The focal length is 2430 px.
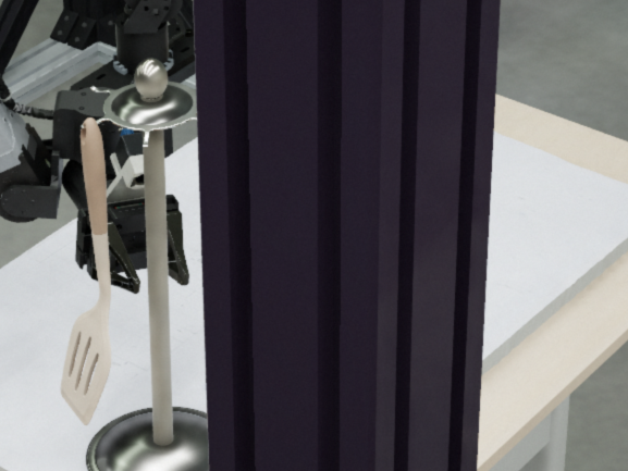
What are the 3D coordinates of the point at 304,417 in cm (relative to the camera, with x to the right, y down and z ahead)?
(-0.4, 6.9, 91.8)

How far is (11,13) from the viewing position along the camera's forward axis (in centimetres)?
408.6

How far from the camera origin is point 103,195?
84.11 inches

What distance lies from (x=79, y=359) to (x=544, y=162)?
29.55 inches

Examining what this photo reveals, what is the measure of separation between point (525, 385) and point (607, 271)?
228 millimetres

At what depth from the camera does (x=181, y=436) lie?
2333 mm

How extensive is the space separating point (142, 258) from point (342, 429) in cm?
147.8

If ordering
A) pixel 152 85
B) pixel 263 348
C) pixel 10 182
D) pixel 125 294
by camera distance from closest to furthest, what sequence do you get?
pixel 263 348
pixel 152 85
pixel 10 182
pixel 125 294

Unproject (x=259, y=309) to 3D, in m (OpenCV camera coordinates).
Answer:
(-0.020, 0.027, 0.903)

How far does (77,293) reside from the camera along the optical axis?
2.565 metres

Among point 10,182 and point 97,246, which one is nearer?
point 97,246

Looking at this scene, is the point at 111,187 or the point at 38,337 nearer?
the point at 111,187

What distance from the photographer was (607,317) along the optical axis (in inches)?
100.99

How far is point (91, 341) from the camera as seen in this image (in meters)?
2.221

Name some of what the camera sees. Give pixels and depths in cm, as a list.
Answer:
- slotted spatula [74, 395]: 224.7 cm
- utensil stand [174, 465]: 230.2 cm

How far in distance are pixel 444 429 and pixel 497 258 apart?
1.675 meters

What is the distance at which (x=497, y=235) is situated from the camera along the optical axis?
2656mm

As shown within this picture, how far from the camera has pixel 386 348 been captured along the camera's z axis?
88.6 cm
